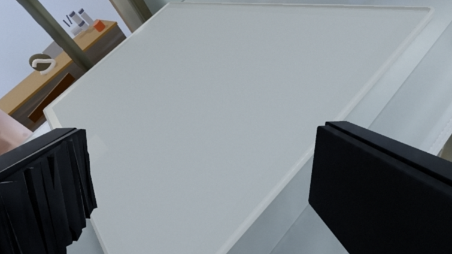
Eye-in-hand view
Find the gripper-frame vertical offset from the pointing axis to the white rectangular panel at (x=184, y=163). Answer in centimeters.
Down: 4.8 cm
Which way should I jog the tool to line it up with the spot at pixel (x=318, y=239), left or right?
Right
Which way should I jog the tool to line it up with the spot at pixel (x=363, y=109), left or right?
Right
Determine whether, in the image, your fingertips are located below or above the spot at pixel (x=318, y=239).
Above
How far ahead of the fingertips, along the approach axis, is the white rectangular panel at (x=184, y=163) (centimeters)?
11.7 cm
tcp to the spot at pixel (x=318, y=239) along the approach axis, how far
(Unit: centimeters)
3.8 cm
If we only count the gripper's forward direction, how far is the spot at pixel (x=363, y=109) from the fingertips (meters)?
0.094 m
